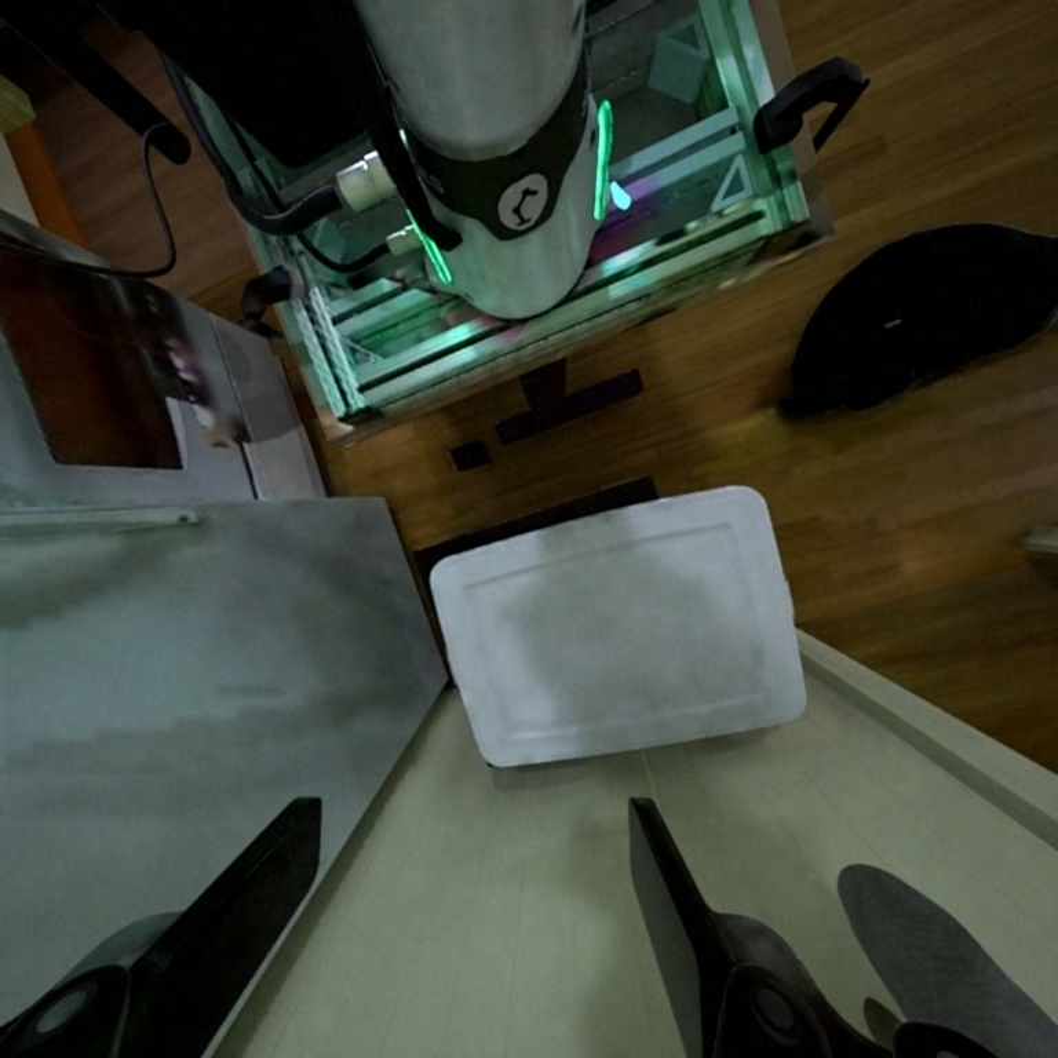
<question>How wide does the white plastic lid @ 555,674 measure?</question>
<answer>Approx. 576 mm</answer>
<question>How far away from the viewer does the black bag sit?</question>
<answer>Approx. 867 mm</answer>
